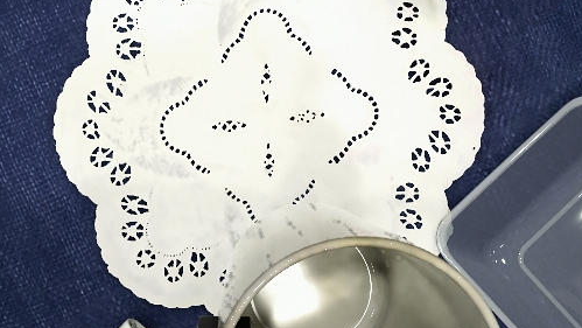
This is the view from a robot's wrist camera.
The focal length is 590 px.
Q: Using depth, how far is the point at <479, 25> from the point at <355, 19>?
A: Best guess: 3.0 inches.
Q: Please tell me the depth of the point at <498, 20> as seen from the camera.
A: 14.3 inches or so.
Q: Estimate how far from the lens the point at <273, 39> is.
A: Somewhere near 13.7 inches.
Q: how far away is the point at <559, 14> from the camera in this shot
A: The depth is 14.3 inches.
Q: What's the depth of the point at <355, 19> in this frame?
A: The depth is 13.7 inches.
